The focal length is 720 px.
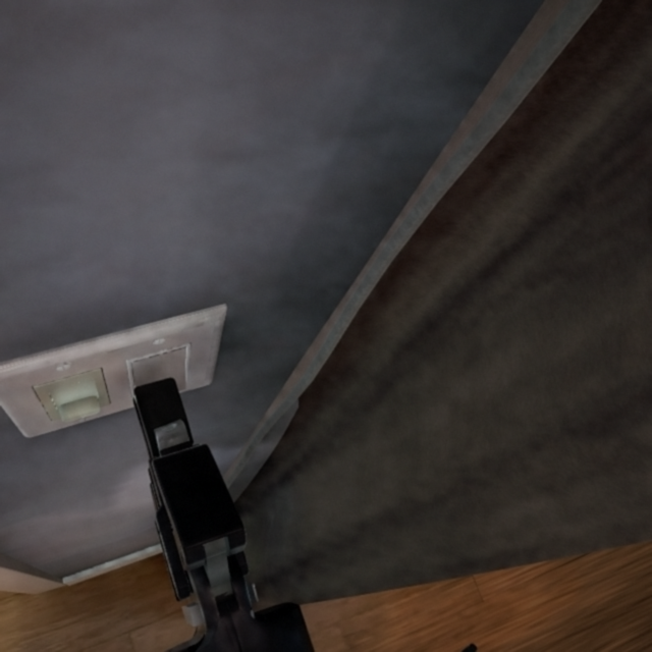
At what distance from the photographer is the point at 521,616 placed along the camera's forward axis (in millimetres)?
1555

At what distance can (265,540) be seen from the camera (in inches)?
39.81

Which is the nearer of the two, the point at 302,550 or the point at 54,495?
the point at 54,495

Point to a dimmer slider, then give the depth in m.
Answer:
(78, 412), 0.394 m

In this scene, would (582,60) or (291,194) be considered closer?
(582,60)

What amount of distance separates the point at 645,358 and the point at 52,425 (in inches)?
12.60

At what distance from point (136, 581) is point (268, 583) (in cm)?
52.7

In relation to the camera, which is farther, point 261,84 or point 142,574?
point 142,574

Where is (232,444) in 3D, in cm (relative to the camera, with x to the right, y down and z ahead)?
(-9.2, 11.7, 70.9)

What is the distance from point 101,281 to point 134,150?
0.281 feet

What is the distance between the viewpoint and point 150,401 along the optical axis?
371mm

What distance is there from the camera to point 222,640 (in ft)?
1.03

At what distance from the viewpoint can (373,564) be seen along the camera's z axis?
0.62 m

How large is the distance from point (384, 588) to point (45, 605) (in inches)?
37.61

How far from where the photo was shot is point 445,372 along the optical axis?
1.453 feet

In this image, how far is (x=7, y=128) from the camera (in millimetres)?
189

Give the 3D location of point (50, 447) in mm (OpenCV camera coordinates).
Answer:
(-185, 82, 483)

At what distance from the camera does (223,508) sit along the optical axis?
31.3 cm
